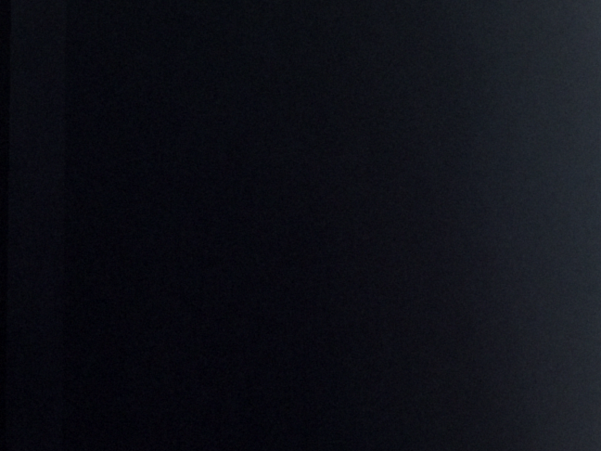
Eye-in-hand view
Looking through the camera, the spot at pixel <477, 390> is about 8.9 cm away.
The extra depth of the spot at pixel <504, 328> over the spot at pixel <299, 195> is 2.4 cm.
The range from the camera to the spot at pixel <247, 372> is 6.4 cm.
